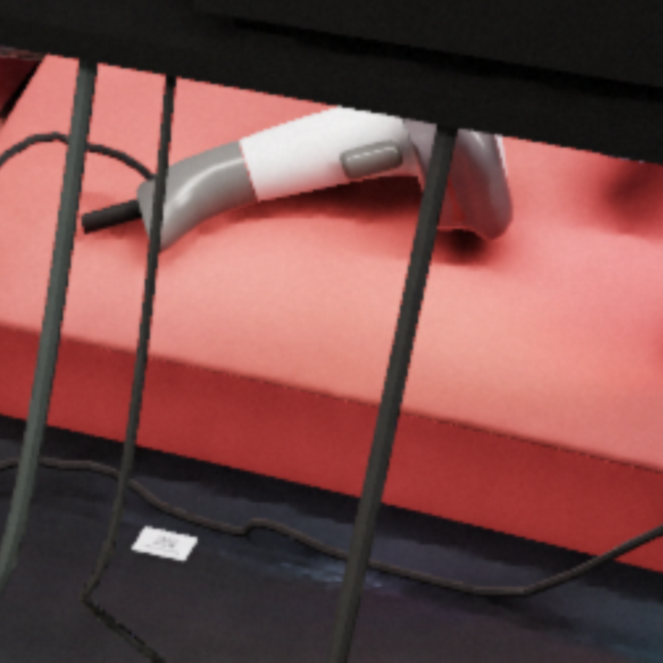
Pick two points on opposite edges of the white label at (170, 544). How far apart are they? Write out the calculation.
Physical size ≈ 2.2 cm
Edge pixels: (139, 538), (191, 549)
Size in pixels = √((191 - 139)² + (549 - 538)²) = 53 px
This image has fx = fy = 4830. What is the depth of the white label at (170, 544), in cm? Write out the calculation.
Depth = focal length × physical size / size in pixels = 4830 × 2.2 / 53 = 200.5 cm
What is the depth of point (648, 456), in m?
1.876
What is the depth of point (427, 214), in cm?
150.2
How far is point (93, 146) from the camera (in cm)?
203.2
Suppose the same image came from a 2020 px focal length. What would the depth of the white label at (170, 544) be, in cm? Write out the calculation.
Depth = focal length × physical size / size in pixels = 2020 × 2.2 / 53 = 83.8 cm
